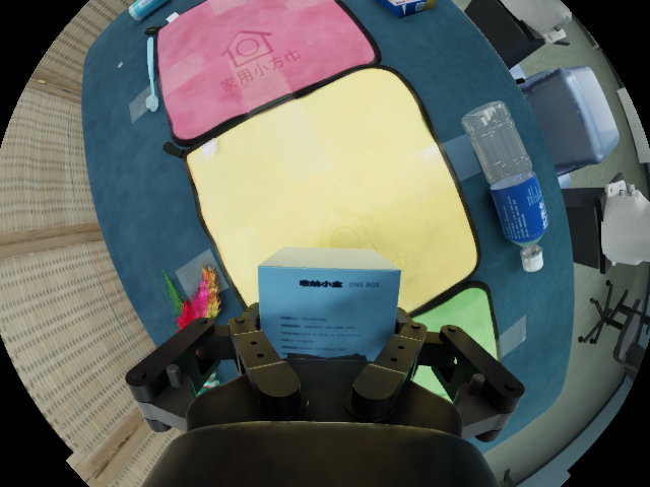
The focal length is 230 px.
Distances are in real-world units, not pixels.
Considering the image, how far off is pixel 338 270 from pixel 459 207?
0.204 meters

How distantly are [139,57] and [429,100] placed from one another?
47.4 cm

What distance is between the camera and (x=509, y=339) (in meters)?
0.266

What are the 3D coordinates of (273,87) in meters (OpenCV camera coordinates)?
(-0.060, -0.183, 0.227)

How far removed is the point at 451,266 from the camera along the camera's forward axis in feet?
0.807

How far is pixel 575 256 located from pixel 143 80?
924mm

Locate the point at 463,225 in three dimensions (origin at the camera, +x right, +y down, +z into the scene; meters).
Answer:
(0.162, -0.021, 0.240)

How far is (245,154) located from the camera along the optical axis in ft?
0.780

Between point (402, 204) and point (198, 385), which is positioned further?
point (402, 204)

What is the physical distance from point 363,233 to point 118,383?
2.076 ft

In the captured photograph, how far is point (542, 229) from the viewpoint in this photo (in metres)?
0.180

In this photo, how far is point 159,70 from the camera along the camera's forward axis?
222mm

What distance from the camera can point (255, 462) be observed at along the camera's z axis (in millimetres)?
18

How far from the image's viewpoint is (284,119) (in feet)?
0.766

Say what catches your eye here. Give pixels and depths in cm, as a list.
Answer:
- light blue toothbrush (151, 100): 21.7 cm
- pink towel (212, 83): 22.4 cm
- colourful feather shuttlecock (200, 305): 24.7 cm
- clear plastic bottle (498, 162): 18.8 cm
- yellow towel (331, 162): 23.8 cm

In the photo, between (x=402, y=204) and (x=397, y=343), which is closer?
(x=397, y=343)

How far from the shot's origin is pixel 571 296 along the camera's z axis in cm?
25.4

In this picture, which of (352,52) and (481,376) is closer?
(481,376)
